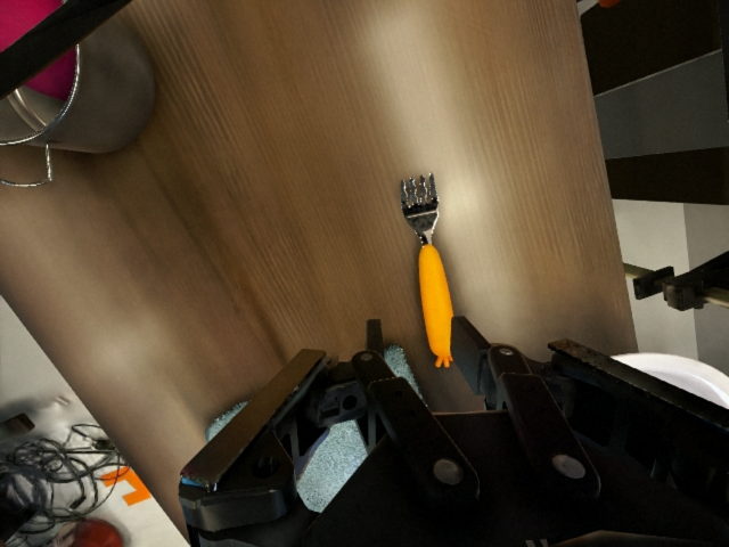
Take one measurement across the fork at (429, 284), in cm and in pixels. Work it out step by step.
Actual size ≈ 12.6 cm
Opposite edges: (420, 205), (440, 365)
Size in the image = sqrt((440 - 420)^2 + (365 - 205)^2) = 161 px
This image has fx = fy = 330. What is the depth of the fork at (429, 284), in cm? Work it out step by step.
Depth = focal length * actual size / size in the image = 330 * 12.6 / 161 = 25.8 cm
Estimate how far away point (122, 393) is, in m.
0.27
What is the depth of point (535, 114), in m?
0.23
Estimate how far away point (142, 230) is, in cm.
23.4
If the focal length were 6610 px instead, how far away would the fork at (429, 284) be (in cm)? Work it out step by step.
Depth = focal length * actual size / size in the image = 6610 * 12.6 / 161 = 517.3 cm
